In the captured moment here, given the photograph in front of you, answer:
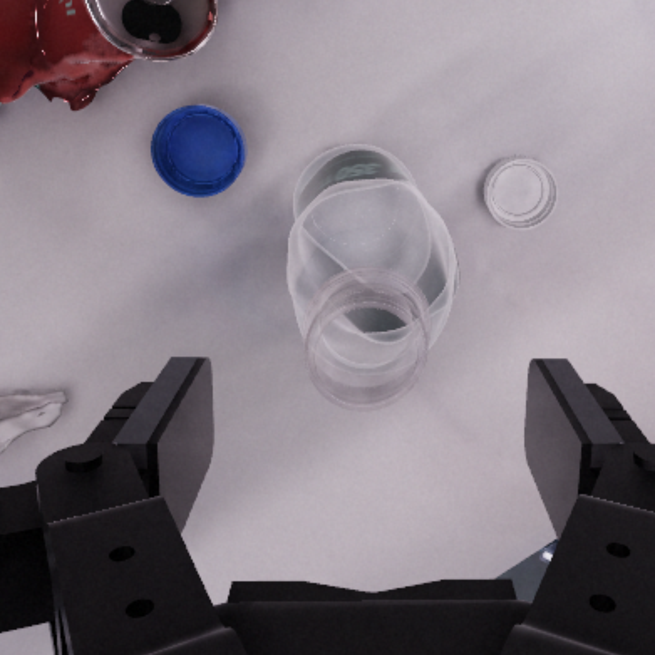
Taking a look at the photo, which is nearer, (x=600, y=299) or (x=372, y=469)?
(x=600, y=299)

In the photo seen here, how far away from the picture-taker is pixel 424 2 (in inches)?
12.49

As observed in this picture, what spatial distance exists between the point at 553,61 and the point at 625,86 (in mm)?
35

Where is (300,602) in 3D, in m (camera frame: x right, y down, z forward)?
(-0.002, 0.028, 0.086)

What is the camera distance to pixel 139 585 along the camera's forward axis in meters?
0.079

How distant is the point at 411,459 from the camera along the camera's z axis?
1.286 feet

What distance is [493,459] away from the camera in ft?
1.278

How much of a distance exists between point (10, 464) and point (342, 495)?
16.1 centimetres

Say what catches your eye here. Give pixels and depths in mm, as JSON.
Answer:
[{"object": "white bottle cap", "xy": [530, 198], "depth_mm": 342}, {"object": "small clear bottle", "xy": [367, 211], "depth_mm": 213}, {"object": "blue bottle cap", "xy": [180, 141], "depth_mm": 342}]

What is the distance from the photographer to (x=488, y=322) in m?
0.365

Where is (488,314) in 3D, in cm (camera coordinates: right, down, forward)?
(7.7, -0.7, 36.4)

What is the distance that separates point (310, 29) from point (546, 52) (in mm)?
104

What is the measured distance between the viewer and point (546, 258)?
0.353 meters

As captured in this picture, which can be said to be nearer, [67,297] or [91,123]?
[91,123]

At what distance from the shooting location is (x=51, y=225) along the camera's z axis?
1.183 ft

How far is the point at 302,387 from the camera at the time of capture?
382mm

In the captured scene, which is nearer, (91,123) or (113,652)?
(113,652)

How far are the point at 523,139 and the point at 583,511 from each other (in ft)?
0.901
